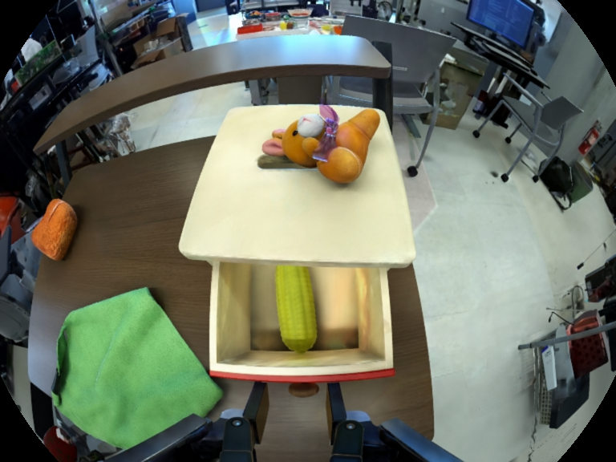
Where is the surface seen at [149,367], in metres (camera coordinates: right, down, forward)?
(-0.172, 0.149, 0.183)

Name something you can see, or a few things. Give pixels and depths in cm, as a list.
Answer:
- green cloth [113,397]: 15.1 cm
- yellow corn [297,300]: 18.6 cm
- orange toy [339,154]: 11.6 cm

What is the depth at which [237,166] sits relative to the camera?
16.1cm

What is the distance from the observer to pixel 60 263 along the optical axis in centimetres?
23.3

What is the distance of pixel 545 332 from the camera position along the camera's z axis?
29.94 inches

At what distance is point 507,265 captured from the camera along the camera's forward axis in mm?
964

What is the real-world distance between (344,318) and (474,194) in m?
1.422

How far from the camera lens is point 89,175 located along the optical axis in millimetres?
320

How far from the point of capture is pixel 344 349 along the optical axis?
0.649 ft

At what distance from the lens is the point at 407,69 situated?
712 millimetres

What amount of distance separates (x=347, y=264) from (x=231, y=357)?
4.24 inches

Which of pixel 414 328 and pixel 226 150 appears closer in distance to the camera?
pixel 226 150

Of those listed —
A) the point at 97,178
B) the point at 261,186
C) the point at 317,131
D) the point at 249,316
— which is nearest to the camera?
the point at 317,131

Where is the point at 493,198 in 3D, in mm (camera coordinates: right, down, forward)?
(1203, -210, 1175)

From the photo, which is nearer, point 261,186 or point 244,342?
point 261,186

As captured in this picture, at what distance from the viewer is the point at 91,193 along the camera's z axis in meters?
0.297

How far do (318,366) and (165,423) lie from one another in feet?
0.643

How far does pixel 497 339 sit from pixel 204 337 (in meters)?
1.254
